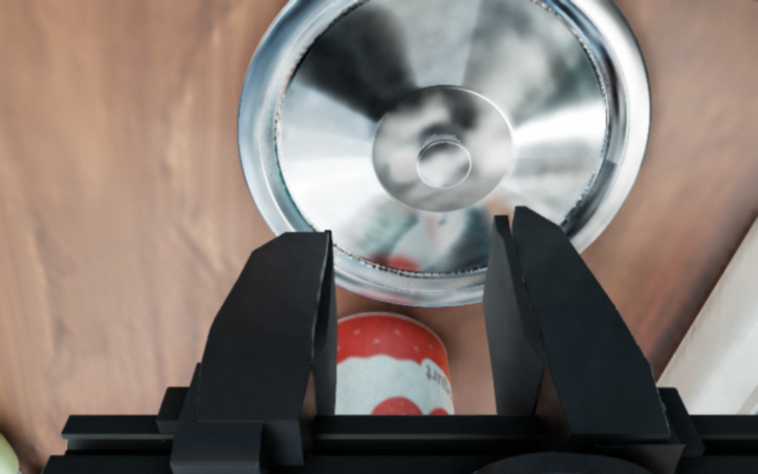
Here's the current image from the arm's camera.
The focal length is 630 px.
How far would my fingertips travel in a straight line to get to the spot at (213, 180)? Reply in plain English.
Answer:
About 66 millimetres from the spot at (213, 180).
Please report the distance between the fingertips and the spot at (44, 286). Reply in plain English.
Answer:
Close to 120 millimetres.
By how much, and which way, is the spot at (644, 0) off to the side of the gripper? Reply in plain English.
Answer:
51 millimetres right or so.
